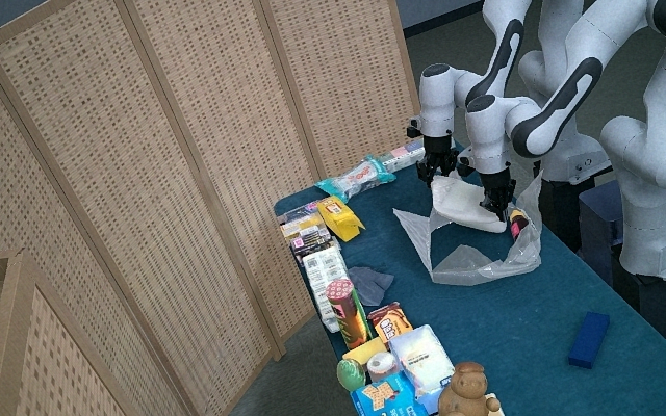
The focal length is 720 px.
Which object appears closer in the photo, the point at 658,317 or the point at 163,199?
the point at 658,317

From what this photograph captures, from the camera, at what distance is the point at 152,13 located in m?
2.342

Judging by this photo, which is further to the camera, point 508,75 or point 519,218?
point 519,218

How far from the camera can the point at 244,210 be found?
2799mm

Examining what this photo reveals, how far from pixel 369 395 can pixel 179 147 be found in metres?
1.214

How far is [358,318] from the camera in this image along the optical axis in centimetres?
183.9

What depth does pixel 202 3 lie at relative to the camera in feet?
8.076

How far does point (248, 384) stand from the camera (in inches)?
116.37

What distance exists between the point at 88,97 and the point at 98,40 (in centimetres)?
17.7

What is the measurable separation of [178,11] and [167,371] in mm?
1242

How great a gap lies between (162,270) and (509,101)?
1375mm

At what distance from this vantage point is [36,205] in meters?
1.982

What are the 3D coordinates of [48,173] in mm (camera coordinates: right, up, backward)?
(-818, 100, -2082)

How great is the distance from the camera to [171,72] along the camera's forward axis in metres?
2.439

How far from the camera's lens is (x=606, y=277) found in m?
2.167

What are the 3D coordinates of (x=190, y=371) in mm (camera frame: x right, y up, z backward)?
(-524, -605, -2673)

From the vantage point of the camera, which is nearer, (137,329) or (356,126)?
(137,329)
